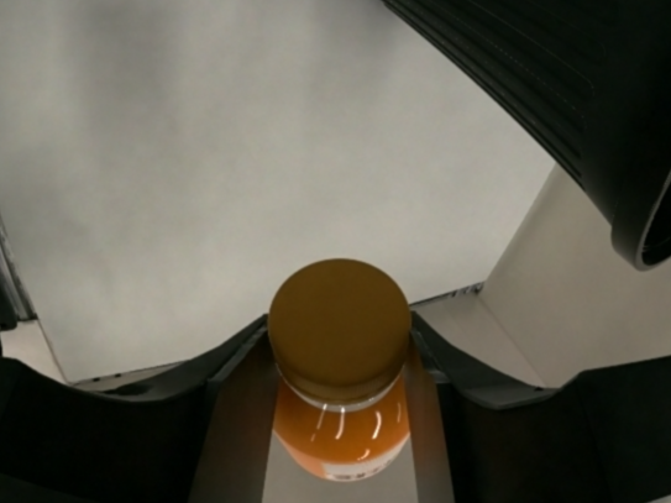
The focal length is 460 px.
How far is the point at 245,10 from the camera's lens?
286mm

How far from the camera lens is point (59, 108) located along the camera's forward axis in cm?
27.3

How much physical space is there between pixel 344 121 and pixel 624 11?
303 millimetres

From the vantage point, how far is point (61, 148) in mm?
296

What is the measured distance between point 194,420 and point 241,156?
327mm

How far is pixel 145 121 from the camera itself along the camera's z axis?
12.40 inches

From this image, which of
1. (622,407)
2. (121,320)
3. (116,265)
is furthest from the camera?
(121,320)

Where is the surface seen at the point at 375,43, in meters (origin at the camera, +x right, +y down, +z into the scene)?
(0.033, -0.174, 0.353)

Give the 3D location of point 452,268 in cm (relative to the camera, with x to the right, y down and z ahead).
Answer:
(18.7, 2.9, 71.0)

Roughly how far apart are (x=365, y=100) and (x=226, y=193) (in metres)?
0.151

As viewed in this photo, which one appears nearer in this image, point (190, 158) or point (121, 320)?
point (190, 158)

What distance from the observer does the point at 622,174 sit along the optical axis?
0.475 ft

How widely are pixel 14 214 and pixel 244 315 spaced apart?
30.4cm

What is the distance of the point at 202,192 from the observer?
38.9cm

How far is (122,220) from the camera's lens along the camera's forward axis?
371 millimetres

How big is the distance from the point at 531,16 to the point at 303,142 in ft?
0.872

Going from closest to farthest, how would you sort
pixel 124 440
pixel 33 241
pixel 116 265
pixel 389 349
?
pixel 124 440
pixel 389 349
pixel 33 241
pixel 116 265

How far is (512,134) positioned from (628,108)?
42.8 centimetres

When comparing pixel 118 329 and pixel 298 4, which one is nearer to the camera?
pixel 298 4

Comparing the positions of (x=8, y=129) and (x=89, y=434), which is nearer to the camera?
(x=89, y=434)

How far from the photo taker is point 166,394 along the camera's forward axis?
0.233 feet

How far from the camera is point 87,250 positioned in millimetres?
374

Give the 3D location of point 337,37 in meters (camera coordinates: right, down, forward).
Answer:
(0.001, -0.170, 0.334)
